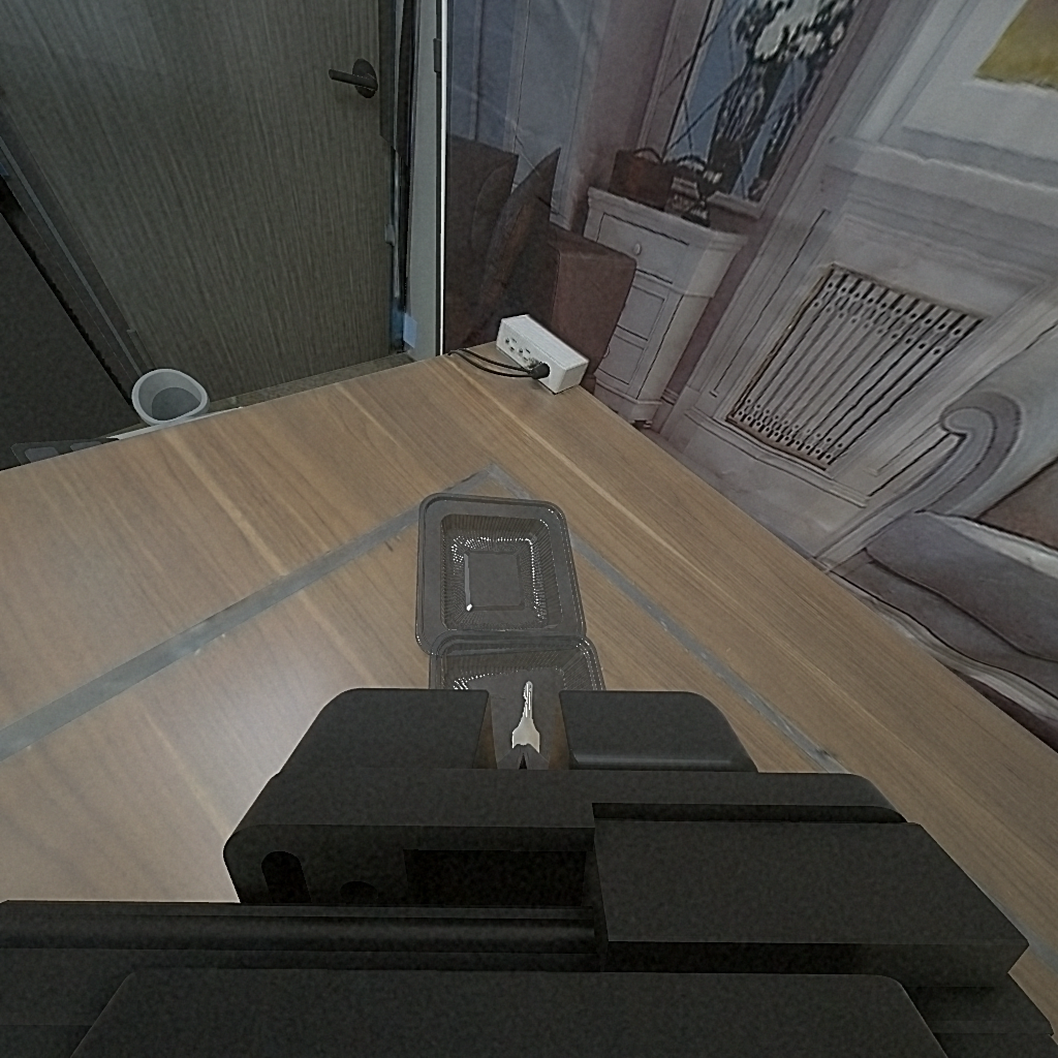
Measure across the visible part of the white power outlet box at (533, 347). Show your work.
True span: about 15.6 cm
Edge pixels: (501, 323), (579, 383)
Span in pixels = sqrt((579 - 501)^2 + (383 - 323)^2) = 98 px
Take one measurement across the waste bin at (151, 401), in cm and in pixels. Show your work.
True span: about 16.4 cm
Edge pixels: (163, 368), (175, 420)
Span in pixels = sqrt((175 - 163)^2 + (420 - 368)^2) = 53 px
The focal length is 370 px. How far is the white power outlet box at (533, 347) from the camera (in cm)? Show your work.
Depth = focal length * true span / span in pixels = 370 * 15.6 / 98 = 58.9 cm
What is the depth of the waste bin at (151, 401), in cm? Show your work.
Depth = focal length * true span / span in pixels = 370 * 16.4 / 53 = 114.5 cm
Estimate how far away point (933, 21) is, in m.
0.28
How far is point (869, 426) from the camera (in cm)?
42.4
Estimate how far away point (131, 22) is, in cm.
81.7
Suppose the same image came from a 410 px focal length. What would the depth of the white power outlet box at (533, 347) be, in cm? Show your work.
Depth = focal length * true span / span in pixels = 410 * 15.6 / 98 = 65.3 cm
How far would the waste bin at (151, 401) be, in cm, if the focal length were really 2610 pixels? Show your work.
Depth = focal length * true span / span in pixels = 2610 * 16.4 / 53 = 807.6 cm
